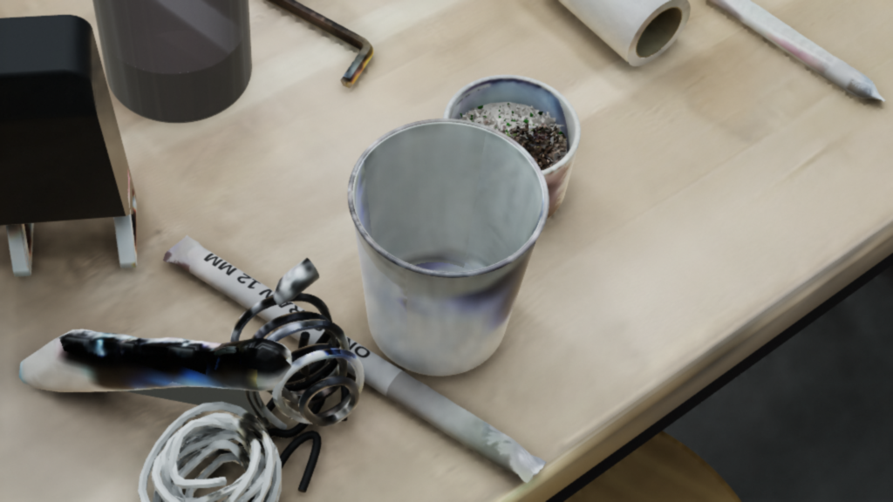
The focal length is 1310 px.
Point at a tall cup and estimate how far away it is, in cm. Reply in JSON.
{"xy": [421, 272], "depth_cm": 62.2}
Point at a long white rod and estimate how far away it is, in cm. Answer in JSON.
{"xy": [792, 38], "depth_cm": 87.8}
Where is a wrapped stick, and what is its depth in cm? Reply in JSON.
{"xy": [487, 444], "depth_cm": 68.4}
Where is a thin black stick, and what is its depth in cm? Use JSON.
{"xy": [359, 61], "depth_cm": 84.6}
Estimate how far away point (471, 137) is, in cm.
68.4
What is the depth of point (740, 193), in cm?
81.1
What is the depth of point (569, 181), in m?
0.809
